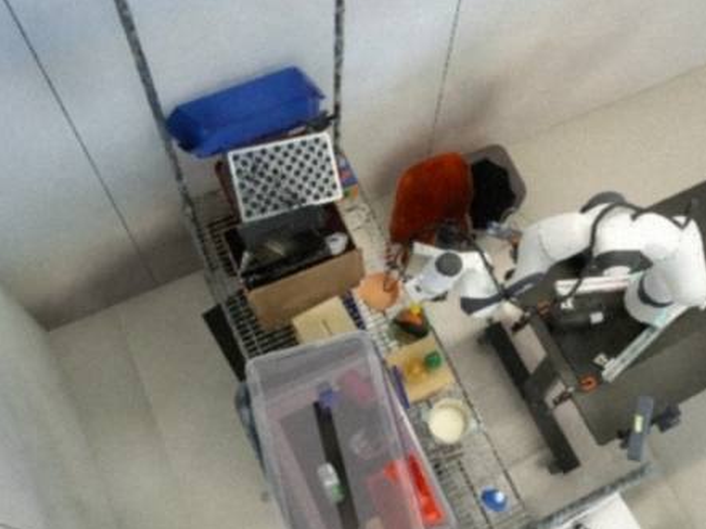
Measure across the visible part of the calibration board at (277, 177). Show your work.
Physical size ≈ 29.5 cm
Opposite edges: (234, 187), (334, 165)
Apparent size = sqrt((334 - 234)^2 + (187 - 165)^2) = 102 px
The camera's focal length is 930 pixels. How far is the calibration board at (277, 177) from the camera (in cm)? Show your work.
Depth = focal length * physical size / apparent size = 930 * 29.5 / 102 = 269.0 cm
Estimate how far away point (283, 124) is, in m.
2.588
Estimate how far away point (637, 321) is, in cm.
288.4
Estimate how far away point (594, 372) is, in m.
2.787
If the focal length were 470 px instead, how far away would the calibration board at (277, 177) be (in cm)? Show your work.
Depth = focal length * physical size / apparent size = 470 * 29.5 / 102 = 135.9 cm
